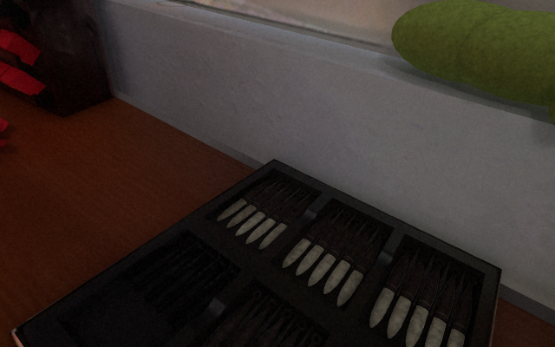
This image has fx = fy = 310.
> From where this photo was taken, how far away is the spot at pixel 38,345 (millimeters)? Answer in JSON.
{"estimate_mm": 169}
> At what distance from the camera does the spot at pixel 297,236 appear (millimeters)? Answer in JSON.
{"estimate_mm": 254}
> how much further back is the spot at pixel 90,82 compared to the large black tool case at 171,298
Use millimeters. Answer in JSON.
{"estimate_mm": 228}
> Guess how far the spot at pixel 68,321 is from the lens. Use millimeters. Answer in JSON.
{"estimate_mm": 188}
